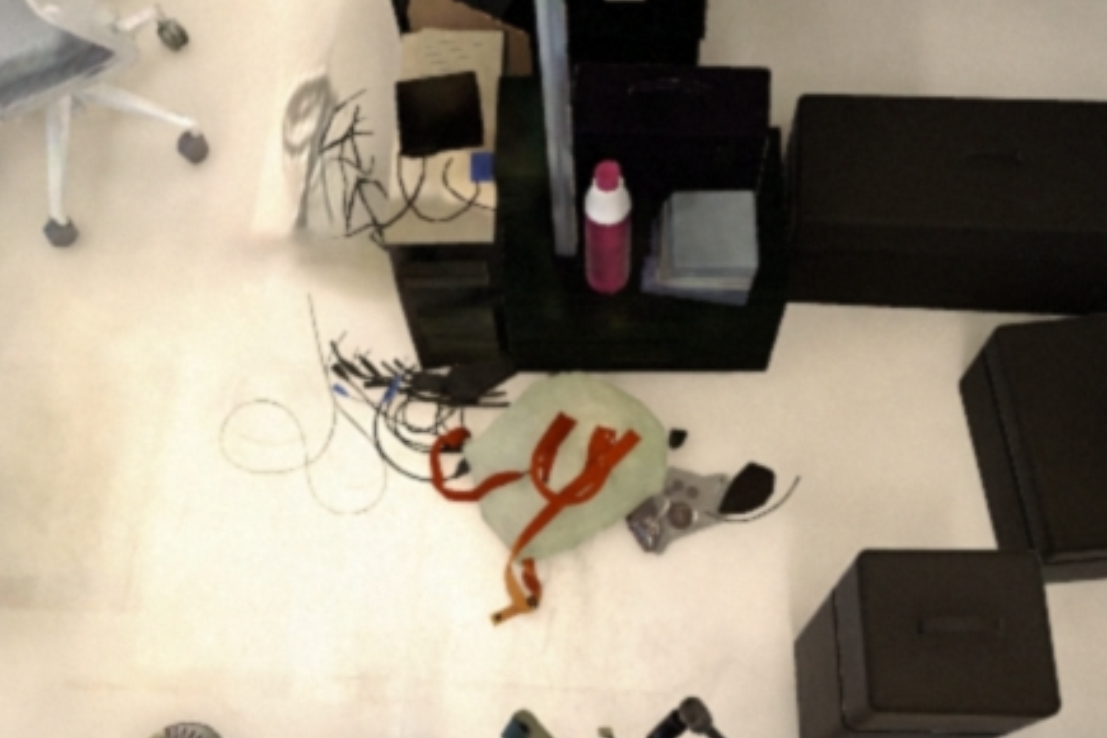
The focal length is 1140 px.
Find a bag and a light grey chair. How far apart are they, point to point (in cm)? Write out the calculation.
Bag: pixel (561, 428), depth: about 218.9 cm
Light grey chair: pixel (80, 36), depth: about 220.4 cm
Offset in the image plane: about 120.1 cm
Depth offset = 220.4 - 218.9 = 1.5 cm
Straight-line distance = sqrt(offset in the image plane^2 + depth offset^2) = sqrt(120.1^2 + 1.5^2) = 120.1 cm
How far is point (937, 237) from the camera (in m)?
2.13
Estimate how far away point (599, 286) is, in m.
2.04
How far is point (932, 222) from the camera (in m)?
2.10
